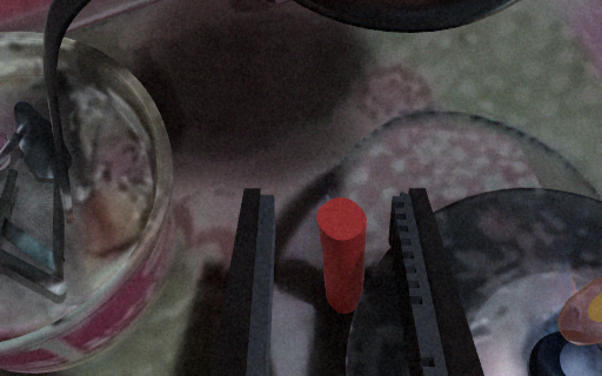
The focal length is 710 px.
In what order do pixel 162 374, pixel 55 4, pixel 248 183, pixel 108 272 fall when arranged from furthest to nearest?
pixel 248 183, pixel 162 374, pixel 108 272, pixel 55 4

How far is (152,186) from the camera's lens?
171 mm

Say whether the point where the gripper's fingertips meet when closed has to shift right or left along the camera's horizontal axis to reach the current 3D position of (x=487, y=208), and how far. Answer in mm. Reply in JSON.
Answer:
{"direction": "right", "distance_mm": 37}

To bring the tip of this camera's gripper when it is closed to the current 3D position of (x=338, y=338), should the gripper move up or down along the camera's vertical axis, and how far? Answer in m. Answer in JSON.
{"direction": "down", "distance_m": 0.034}

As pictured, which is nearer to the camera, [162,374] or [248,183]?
[162,374]

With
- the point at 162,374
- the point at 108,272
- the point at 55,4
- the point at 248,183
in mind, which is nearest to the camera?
the point at 55,4

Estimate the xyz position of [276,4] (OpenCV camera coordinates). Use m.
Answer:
(-0.008, -0.060, 0.231)

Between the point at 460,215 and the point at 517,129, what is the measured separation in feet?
0.187

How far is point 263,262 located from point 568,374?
2.49 inches

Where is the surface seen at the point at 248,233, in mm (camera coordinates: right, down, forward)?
(-10, 9, 140)

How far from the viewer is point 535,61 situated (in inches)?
8.72

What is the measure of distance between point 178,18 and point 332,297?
0.353 ft

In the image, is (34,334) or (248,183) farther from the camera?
(248,183)

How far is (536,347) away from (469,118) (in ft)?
0.283

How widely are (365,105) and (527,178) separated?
0.052m

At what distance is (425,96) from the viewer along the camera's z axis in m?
0.217

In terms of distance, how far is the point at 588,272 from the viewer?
156 millimetres

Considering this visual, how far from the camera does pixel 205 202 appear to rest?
20.3cm

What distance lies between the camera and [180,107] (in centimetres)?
21.6

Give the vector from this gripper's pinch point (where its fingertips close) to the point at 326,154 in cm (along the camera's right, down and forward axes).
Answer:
(0.0, -1.6, 5.3)

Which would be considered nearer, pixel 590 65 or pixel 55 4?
pixel 55 4

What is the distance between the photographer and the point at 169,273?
0.194 meters

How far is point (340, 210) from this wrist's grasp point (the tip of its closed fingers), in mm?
3

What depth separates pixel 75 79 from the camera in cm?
18.1

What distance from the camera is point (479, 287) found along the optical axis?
0.509 ft

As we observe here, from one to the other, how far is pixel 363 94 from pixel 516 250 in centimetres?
7.8

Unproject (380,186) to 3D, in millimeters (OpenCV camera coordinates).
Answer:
(23, -1, 205)
